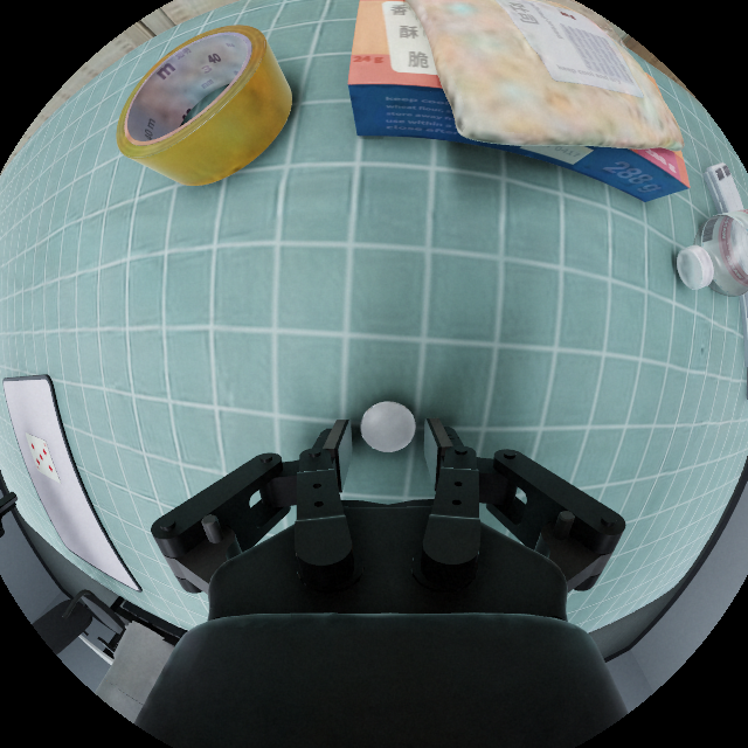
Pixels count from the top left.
- How much space is there between your fingertips and the spot at pixel 326,216? A rough figure will do.
- My estimate: 12 centimeters.
- Say how the jaws should travel, in their own frame, to arrive at the spot at pixel 431,399. A rough figure will do.
- Travel 2 centimeters to the right, 2 centimeters up and 1 centimeter forward.
- Please give the horizontal and the vertical move that line up the jaws with the spot at pixel 312,67. A rough figure will do.
- That's 5 centimeters to the left and 23 centimeters up.
